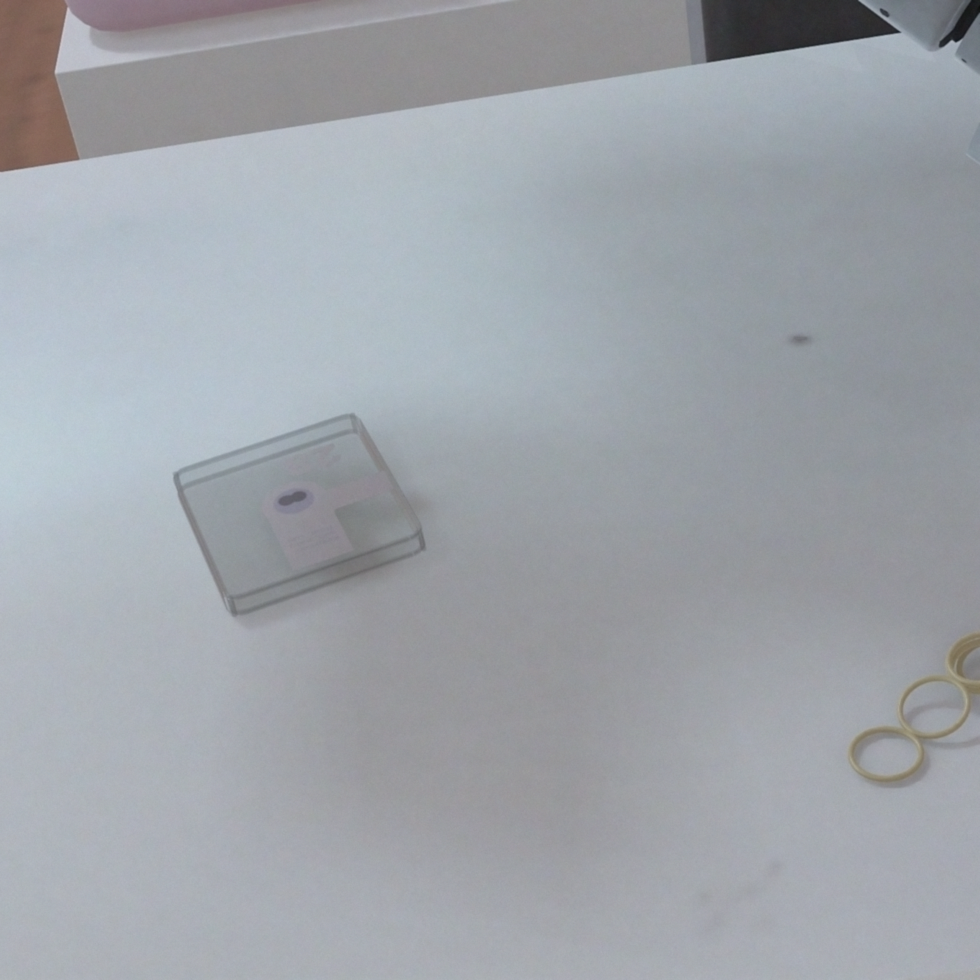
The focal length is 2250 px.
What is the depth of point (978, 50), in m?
0.638
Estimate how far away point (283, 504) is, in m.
0.722
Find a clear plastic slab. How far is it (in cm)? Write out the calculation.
Pixel: (254, 544)
Opposite edges: (199, 546), (394, 478)
Span in the image = √((394 − 199)² + (546 − 478)²) = 207 px
Actual span ≈ 6.6 cm
Depth = focal length × actual span ÷ span in the image = 2250 × 6.6 ÷ 207 = 71.7 cm
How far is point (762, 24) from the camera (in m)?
1.015
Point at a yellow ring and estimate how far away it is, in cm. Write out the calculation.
Pixel: (886, 728)
Opposite edges: (847, 754), (924, 754)
Span in the image = 924 − 847 = 77 px
Actual span ≈ 2.0 cm
Depth = focal length × actual span ÷ span in the image = 2250 × 2.0 ÷ 77 = 58.4 cm
